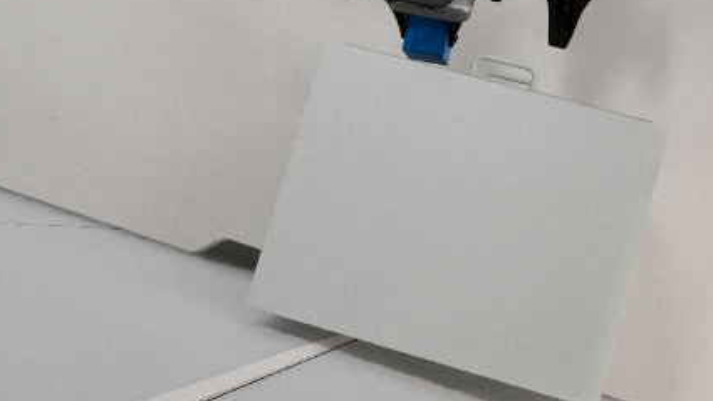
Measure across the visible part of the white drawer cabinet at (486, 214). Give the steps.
True span ≈ 33.9 cm
Edge pixels: (290, 156), (635, 259)
Span in pixels = √((635 - 290)² + (259 - 156)²) = 360 px
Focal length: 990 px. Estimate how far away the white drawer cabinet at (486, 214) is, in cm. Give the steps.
Depth = focal length · true span / span in pixels = 990 · 33.9 / 360 = 93.2 cm
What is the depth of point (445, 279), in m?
0.912
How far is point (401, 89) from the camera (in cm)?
94.2
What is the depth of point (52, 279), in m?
0.838
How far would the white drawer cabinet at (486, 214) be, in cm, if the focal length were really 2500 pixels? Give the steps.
Depth = focal length · true span / span in pixels = 2500 · 33.9 / 360 = 235.4 cm
